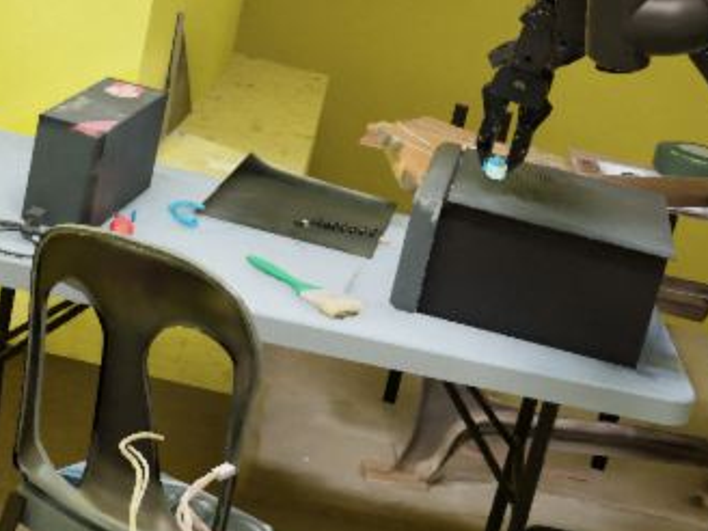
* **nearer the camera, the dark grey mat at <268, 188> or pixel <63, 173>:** pixel <63, 173>
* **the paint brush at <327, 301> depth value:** 2.4 metres
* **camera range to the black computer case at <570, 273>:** 2.4 metres
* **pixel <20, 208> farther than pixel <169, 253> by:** 0.6 metres
